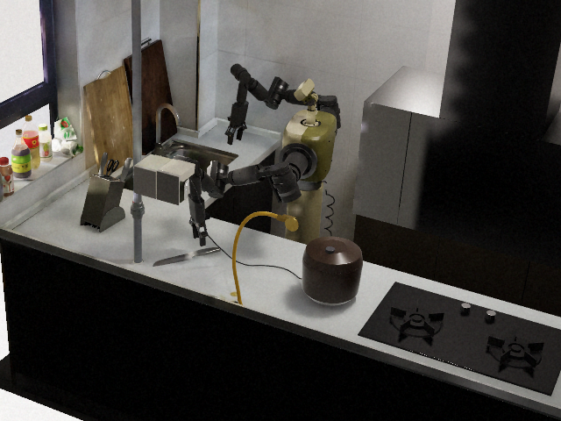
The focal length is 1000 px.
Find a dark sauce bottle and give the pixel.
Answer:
(19, 168)

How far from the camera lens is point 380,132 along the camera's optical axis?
3.23 metres

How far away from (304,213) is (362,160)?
1.19m

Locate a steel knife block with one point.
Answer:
(95, 212)

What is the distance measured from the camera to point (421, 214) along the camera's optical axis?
3288 mm

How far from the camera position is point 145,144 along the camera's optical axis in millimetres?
4940

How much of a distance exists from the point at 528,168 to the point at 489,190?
14.7 cm

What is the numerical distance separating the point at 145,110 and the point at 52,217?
83.3cm

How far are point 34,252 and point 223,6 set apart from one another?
1.67 metres

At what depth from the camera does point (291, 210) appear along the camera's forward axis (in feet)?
14.72

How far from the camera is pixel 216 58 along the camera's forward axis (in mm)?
5192

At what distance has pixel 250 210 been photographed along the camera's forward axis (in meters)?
5.16

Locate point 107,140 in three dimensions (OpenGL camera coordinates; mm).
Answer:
(-816, 329, -4702)

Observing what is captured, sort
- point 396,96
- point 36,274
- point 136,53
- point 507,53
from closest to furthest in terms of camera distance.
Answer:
point 507,53
point 396,96
point 136,53
point 36,274

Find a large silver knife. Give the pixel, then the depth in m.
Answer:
(216, 250), 4.169 m

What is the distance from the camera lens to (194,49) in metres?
4.98

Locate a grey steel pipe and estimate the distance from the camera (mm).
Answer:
(136, 87), 3704 mm

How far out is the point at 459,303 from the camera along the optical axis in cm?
393.5

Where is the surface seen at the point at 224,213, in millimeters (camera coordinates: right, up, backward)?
(-272, -15, -4872)

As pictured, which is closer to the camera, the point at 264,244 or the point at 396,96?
the point at 396,96

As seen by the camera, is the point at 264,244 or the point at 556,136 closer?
the point at 556,136

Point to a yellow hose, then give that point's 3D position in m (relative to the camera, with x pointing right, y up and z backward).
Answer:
(239, 298), at (-0.157, -0.338, -3.835)
